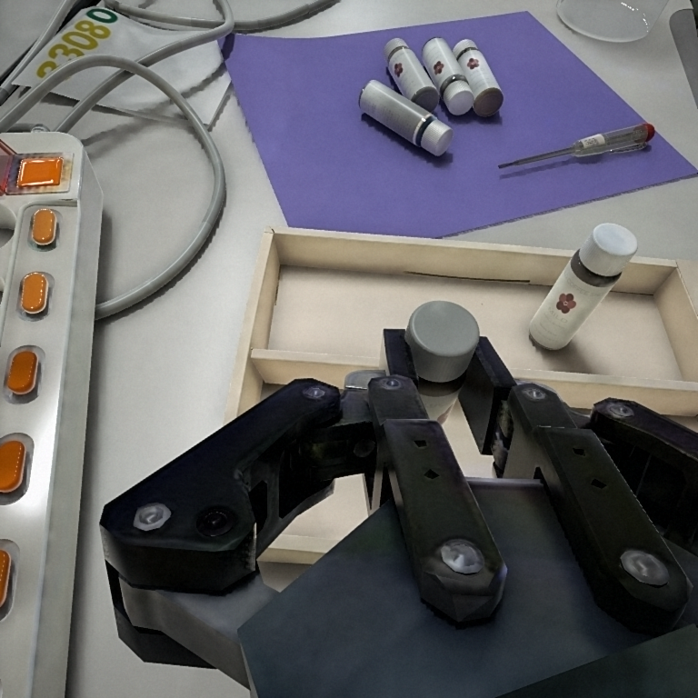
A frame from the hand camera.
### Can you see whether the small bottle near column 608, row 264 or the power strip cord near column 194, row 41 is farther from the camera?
power strip cord

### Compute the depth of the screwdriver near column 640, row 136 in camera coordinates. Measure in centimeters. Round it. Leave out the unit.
40

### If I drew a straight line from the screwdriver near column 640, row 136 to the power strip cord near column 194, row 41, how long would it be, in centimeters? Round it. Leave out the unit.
35

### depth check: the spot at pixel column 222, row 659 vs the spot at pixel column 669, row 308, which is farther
spot at pixel column 669, row 308

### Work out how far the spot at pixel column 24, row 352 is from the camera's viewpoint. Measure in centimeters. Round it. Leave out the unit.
22

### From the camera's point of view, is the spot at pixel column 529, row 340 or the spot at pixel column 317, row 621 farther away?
spot at pixel column 529, row 340

